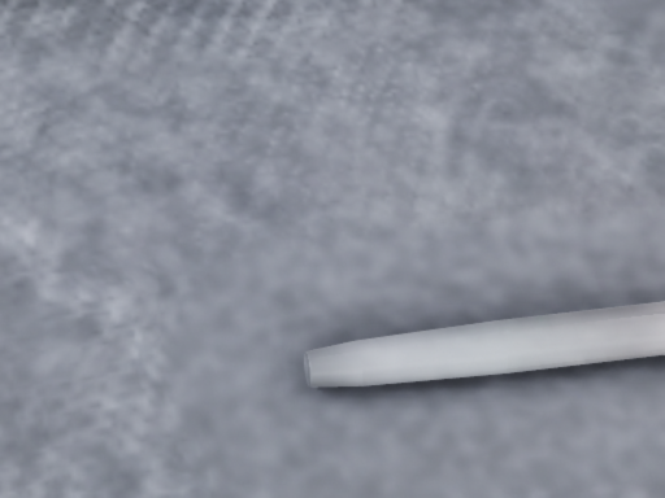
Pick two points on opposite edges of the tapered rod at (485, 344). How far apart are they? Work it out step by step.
Real size ≈ 1.2 cm
Endpoints: (483, 323), (489, 374)
Apparent size = √((489 − 483)² + (374 − 323)²) = 51 px
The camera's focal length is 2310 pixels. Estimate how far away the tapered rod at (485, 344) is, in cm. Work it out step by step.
Depth = focal length × real size ÷ apparent size = 2310 × 1.2 ÷ 51 = 54.4 cm
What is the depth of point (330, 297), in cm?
53.5
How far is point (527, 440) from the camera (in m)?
0.523
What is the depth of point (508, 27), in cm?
58.0
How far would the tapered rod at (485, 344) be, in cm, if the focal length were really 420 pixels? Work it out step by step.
Depth = focal length × real size ÷ apparent size = 420 × 1.2 ÷ 51 = 9.9 cm
